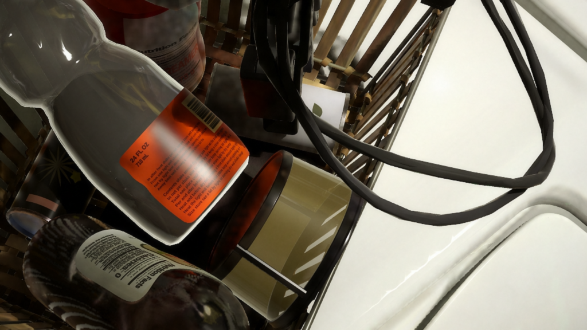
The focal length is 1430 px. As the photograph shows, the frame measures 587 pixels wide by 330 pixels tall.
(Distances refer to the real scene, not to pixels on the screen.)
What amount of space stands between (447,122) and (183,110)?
0.643ft

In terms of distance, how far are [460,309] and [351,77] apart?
16.8 cm

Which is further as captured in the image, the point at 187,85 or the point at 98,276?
the point at 187,85

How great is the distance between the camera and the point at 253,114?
82.4 centimetres

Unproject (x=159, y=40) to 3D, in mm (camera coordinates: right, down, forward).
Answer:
(-80, -75, 856)

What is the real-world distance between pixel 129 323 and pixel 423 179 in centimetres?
25.0

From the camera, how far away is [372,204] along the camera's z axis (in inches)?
23.02

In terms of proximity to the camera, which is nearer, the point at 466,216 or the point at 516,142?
the point at 466,216

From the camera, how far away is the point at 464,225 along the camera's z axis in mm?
904

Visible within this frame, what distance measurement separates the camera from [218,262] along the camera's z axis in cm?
78.7

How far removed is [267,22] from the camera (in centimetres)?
78.9

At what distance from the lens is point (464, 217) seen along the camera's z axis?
2.018 ft

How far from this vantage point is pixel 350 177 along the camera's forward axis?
0.578 meters

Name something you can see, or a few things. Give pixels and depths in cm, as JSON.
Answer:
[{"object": "clear bottle", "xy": [170, 146], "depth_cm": 82.0}, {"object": "translucent cylinder", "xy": [298, 239], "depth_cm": 76.3}, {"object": "slatted basket", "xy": [432, 35], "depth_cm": 86.2}]

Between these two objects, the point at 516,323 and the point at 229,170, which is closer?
the point at 229,170

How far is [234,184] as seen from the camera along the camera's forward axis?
880 millimetres

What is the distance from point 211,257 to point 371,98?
17.9 centimetres

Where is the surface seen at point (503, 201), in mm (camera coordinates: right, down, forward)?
(93, 16, 634)
